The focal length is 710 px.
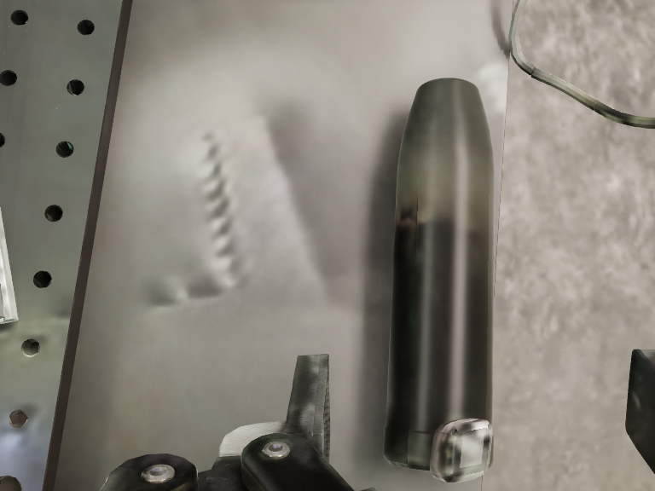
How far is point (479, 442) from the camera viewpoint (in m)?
0.233

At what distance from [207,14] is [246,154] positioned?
0.064 metres

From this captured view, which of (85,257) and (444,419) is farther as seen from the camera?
(85,257)

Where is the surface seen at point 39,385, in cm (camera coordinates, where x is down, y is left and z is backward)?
(5.1, 10.4, -25.8)

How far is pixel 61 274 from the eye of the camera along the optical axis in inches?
10.47

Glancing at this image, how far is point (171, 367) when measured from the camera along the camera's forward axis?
281 millimetres

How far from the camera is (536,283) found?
1314 millimetres

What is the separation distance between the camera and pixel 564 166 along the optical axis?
136.3cm

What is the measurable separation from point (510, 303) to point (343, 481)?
1.239 metres

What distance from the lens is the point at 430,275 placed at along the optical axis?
26.1cm

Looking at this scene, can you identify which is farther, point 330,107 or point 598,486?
point 598,486

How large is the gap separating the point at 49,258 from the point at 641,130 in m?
1.359

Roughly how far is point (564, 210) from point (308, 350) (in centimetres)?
115.7

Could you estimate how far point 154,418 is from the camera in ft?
0.908

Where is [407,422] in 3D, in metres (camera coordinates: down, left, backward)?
(0.063, -0.029, -0.255)

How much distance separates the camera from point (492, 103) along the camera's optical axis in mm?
317

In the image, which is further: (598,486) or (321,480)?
(598,486)

